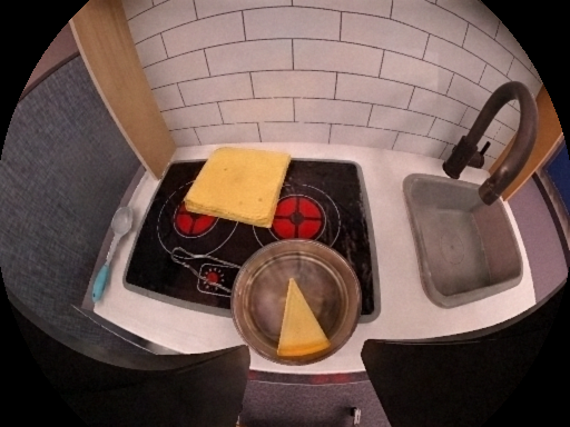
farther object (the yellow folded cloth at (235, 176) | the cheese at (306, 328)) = The yellow folded cloth
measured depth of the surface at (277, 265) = 17.4 cm
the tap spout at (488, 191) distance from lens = 11.9 cm
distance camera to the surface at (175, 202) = 22.2 cm
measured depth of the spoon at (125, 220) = 21.0 cm
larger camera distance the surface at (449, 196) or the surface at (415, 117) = The surface at (449, 196)
